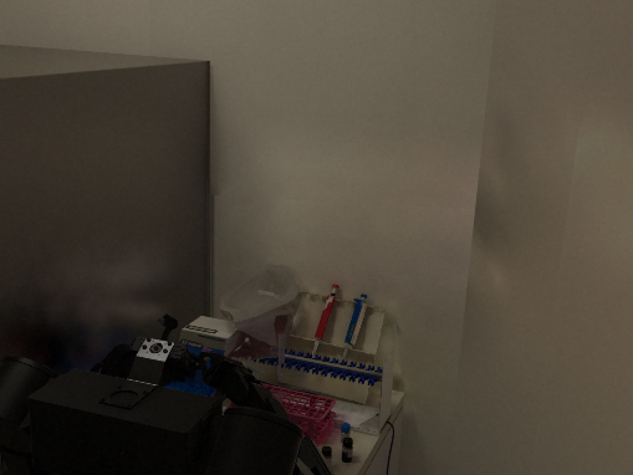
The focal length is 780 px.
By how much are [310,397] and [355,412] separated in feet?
0.420

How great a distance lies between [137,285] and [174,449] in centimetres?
84.4

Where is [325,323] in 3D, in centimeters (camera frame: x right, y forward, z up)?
(2.2, 201.9, -22.6)

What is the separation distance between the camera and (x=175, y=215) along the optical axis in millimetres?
1983

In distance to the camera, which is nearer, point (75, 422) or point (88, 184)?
point (75, 422)

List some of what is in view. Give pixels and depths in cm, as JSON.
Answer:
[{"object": "translucent bag", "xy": [280, 290], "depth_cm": 210.9}]

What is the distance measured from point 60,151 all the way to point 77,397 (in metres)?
0.589

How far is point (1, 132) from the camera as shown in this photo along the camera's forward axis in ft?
4.575

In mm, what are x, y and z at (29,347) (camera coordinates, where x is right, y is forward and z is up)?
(-565, 1539, -217)

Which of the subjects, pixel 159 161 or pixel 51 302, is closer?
pixel 51 302

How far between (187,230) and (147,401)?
3.097 feet

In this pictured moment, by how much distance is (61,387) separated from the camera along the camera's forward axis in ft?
3.846

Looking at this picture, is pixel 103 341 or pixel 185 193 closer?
pixel 103 341

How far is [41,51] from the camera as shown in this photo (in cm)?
206.1

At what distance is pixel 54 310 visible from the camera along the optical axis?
1593 mm

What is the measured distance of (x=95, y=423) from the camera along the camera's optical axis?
110.7 cm

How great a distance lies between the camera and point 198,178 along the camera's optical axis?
2061 millimetres

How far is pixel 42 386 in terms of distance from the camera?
120.7 centimetres
